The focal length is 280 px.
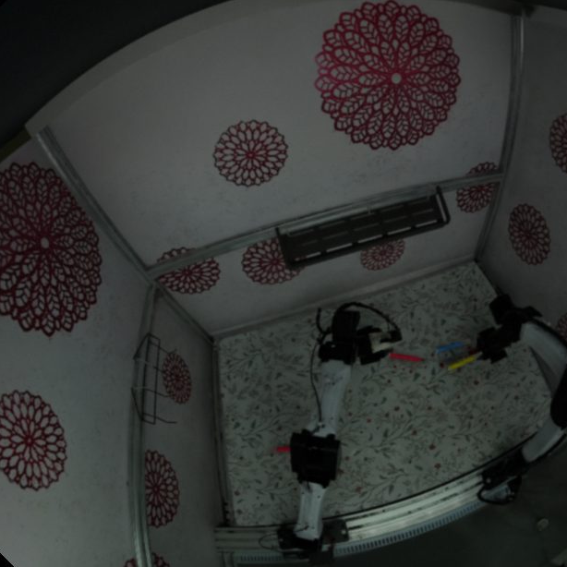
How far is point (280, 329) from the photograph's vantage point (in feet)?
3.362

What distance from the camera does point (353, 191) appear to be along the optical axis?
0.701 meters

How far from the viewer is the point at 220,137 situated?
0.532 metres

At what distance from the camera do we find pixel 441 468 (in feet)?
1.883

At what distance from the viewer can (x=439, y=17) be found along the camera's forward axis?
332 millimetres

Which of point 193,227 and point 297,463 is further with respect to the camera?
point 193,227

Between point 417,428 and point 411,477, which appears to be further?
point 417,428

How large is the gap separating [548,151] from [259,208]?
844mm

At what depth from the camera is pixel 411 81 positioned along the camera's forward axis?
463mm

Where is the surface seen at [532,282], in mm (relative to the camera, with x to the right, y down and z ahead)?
(856, -1, 677)

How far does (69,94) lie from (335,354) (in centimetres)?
80.7

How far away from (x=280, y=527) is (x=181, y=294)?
81.1 cm

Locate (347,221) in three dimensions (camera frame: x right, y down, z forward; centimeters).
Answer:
(17.5, -17.0, 72.7)

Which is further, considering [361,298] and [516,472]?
[361,298]

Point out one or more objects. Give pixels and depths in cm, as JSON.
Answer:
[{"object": "dark grey shelf", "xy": [316, 235], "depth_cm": 73.6}]

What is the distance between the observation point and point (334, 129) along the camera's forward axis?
1.820 ft

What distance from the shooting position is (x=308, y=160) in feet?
2.004

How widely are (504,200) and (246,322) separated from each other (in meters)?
1.083
